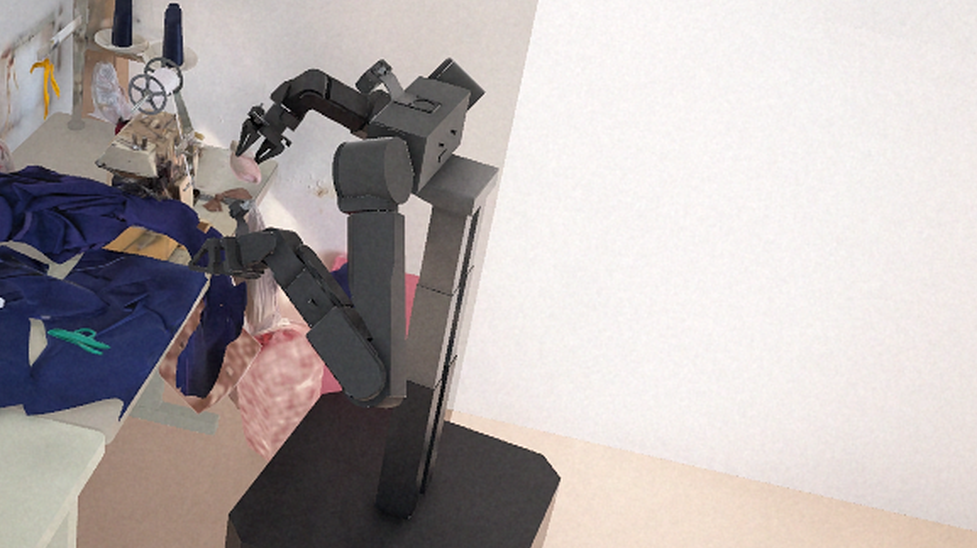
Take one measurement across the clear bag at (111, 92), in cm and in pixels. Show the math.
Real span ≈ 13.8 cm
Edge pixels: (109, 123), (113, 67)
Span in the image = sqrt((113 - 109)^2 + (123 - 67)^2) = 56 px
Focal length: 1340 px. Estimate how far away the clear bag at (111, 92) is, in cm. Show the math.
Distance = focal length * real span / span in the image = 1340 * 13.8 / 56 = 330.2 cm
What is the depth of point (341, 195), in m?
2.353
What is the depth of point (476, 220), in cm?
261.8
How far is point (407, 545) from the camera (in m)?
2.806
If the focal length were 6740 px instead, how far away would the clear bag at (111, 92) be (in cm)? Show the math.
Distance = focal length * real span / span in the image = 6740 * 13.8 / 56 = 1660.9 cm
